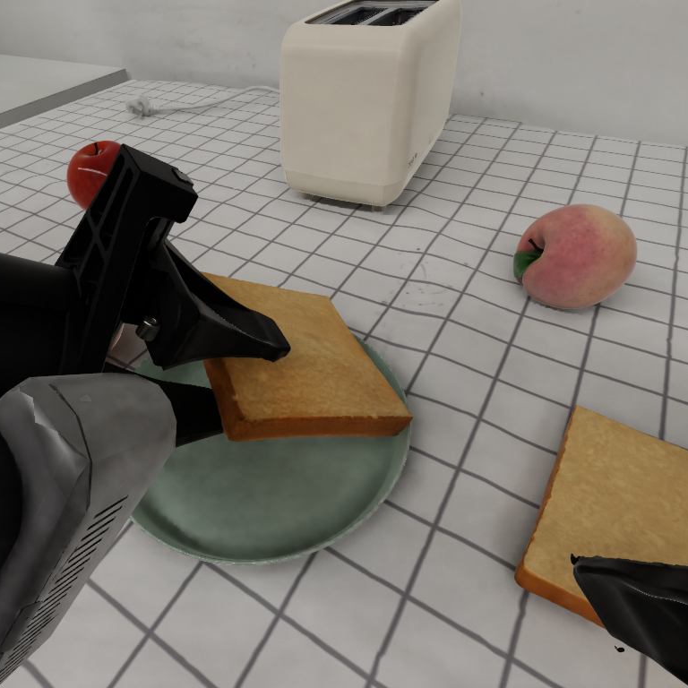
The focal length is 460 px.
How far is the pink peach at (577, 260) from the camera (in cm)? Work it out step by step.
True size ≈ 7.5 cm
Endpoints: (544, 215), (606, 298)
Size in pixels = sqrt((606 - 544)^2 + (298 - 215)^2) = 104 px
Depth = focal length * true size / size in pixels = 460 * 7.5 / 104 = 33.2 cm
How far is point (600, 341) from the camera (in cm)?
33.1
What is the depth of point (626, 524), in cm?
21.9
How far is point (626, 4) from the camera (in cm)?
52.5
